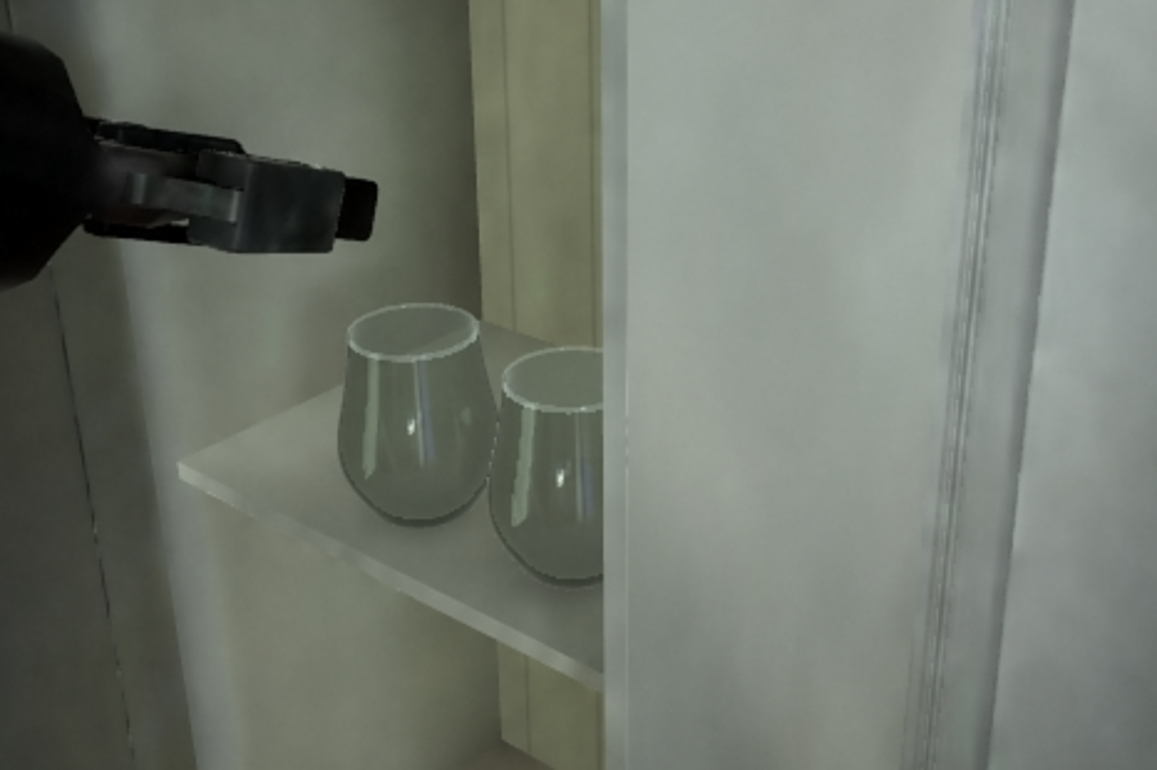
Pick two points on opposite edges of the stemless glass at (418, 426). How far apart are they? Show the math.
True span ≈ 12.2 cm
Edge pixels: (418, 303), (418, 529)
Apparent span = 529 − 303 = 226 px
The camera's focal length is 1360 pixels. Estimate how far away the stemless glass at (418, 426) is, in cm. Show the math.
Distance = focal length × true span / apparent span = 1360 × 12.2 / 226 = 73.4 cm
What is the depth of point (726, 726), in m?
0.662
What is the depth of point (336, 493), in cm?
76.9
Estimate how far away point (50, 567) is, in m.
0.688
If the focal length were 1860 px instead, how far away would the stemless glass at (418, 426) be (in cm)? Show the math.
Distance = focal length × true span / apparent span = 1860 × 12.2 / 226 = 100.4 cm
